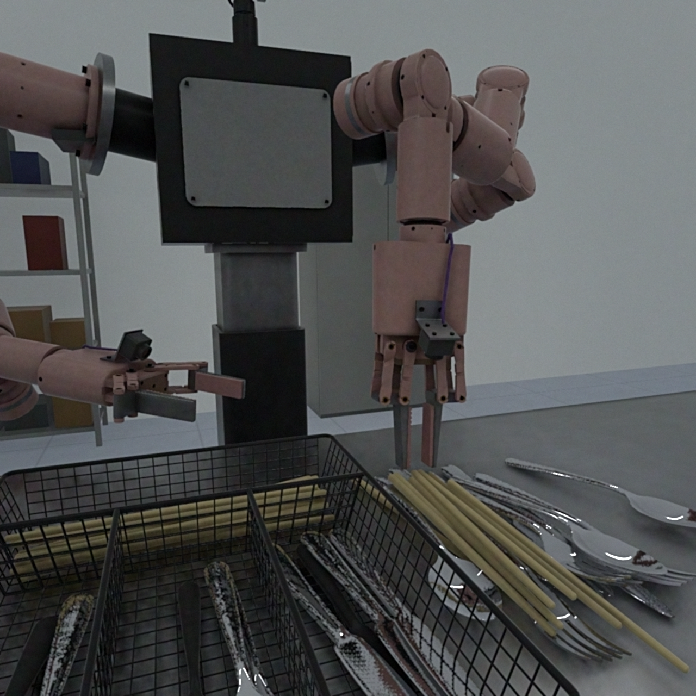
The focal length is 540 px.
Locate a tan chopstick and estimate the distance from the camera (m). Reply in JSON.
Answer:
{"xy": [553, 582], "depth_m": 0.308}

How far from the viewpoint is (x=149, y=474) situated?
53.7cm

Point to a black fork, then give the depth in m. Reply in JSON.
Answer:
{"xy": [193, 598], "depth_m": 0.326}

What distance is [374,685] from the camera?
25.6 centimetres

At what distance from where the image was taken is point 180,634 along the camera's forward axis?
311 mm

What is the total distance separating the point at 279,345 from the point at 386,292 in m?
0.432

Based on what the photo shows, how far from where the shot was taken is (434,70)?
1.535 feet

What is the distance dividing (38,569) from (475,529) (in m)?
0.288

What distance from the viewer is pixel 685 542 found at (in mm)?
402

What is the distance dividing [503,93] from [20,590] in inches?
32.84

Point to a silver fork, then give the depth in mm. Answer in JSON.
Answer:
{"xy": [558, 548], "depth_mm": 367}

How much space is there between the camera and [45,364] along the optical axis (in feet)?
1.821

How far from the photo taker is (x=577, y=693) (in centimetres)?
20.0

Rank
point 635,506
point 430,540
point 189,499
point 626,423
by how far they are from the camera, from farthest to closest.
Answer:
1. point 626,423
2. point 635,506
3. point 189,499
4. point 430,540

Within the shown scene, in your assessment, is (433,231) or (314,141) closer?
(433,231)

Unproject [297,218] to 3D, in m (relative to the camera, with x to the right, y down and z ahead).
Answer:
(-0.077, -0.200, 0.835)

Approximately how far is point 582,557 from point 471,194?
476 mm

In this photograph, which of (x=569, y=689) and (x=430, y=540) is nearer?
(x=569, y=689)

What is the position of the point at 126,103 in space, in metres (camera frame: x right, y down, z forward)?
(-0.313, -0.347, 0.768)

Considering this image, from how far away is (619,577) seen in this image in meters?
0.324

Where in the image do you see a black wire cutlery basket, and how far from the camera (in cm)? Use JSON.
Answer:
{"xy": [568, 686], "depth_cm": 20.3}
